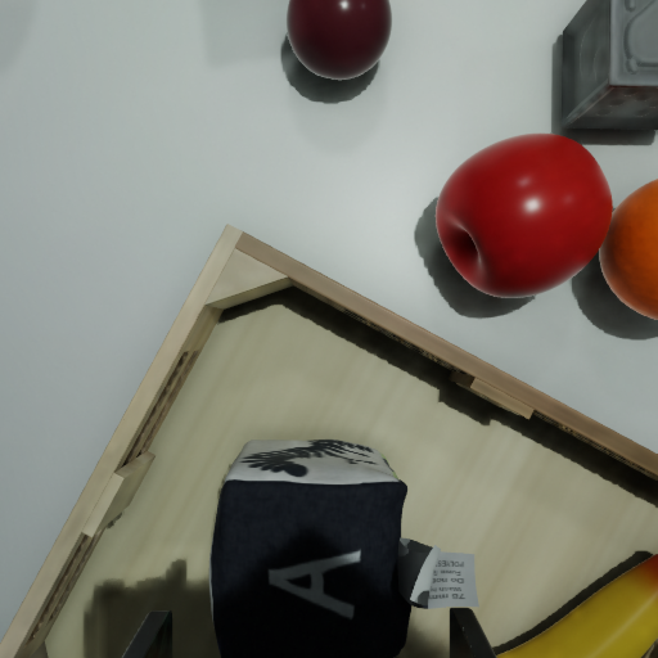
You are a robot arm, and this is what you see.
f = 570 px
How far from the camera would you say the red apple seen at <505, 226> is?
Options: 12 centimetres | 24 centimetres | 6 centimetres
24 centimetres
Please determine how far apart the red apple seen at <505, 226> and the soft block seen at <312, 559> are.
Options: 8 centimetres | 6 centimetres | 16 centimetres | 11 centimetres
16 centimetres
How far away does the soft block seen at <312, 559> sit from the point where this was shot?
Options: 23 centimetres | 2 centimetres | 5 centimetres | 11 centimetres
23 centimetres
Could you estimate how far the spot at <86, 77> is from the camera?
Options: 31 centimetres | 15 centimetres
31 centimetres
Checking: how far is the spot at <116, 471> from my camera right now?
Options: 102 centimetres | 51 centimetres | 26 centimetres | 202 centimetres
26 centimetres
